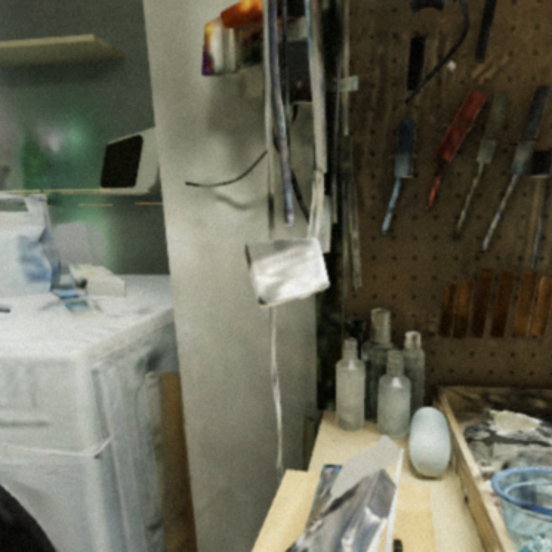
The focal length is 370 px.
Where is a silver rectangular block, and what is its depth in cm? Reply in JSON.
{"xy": [289, 261], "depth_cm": 29.2}
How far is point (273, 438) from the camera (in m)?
0.590
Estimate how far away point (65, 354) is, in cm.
56.4
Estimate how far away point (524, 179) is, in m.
0.442
